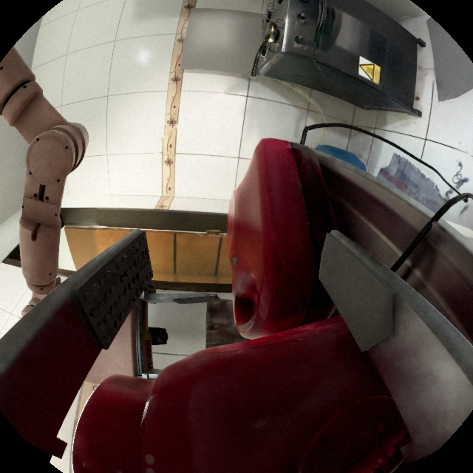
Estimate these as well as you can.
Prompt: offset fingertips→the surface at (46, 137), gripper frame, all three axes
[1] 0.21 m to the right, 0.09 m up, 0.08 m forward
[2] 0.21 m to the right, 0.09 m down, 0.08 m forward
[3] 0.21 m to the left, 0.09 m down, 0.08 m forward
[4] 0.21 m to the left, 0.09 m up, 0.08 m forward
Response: 4

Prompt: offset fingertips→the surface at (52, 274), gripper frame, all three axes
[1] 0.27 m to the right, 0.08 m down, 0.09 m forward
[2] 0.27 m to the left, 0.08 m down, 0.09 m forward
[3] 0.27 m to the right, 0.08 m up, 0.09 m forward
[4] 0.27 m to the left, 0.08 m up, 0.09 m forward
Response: 2

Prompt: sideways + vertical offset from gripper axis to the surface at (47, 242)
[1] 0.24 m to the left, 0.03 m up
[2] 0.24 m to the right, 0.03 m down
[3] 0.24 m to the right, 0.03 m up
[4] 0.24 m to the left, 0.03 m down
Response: 4

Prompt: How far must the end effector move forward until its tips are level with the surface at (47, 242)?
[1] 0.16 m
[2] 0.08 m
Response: 2

